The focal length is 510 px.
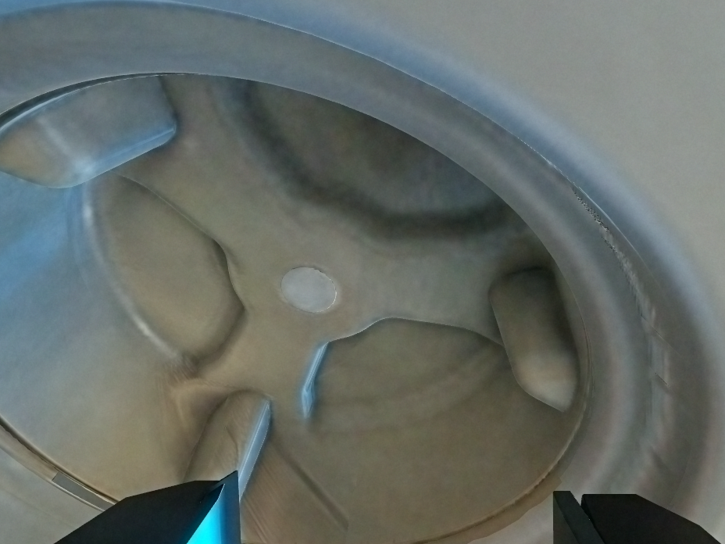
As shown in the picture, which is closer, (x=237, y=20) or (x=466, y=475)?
(x=237, y=20)

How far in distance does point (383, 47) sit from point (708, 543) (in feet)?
0.249

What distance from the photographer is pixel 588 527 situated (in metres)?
0.054

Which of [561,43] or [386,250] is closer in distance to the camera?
[561,43]

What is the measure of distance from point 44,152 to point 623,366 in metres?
0.179

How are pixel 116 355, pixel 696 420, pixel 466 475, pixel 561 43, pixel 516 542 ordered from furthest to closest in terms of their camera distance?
pixel 116 355, pixel 466 475, pixel 516 542, pixel 696 420, pixel 561 43

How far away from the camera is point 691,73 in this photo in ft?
0.236

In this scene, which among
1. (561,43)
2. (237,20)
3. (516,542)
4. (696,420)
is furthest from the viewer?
(516,542)

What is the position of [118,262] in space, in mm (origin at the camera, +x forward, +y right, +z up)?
(270, -124, 5)

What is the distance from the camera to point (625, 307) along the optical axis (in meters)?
0.131

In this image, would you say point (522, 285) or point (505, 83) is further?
point (522, 285)

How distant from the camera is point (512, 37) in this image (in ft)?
0.238

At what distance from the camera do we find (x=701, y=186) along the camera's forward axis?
8.1 cm

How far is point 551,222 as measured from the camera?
12.1 cm

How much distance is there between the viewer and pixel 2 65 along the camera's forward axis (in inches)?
4.57

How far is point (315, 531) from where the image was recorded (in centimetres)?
26.2

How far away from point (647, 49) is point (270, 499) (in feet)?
0.890

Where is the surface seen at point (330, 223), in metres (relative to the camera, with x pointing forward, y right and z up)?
(0.225, -0.013, 0.021)

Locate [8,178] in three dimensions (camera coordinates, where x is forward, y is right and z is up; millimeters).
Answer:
(186, -121, 32)

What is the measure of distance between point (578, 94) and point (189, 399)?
275 mm

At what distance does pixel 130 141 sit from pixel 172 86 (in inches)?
1.20

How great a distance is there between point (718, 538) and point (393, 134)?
17.9cm

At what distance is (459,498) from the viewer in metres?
0.240
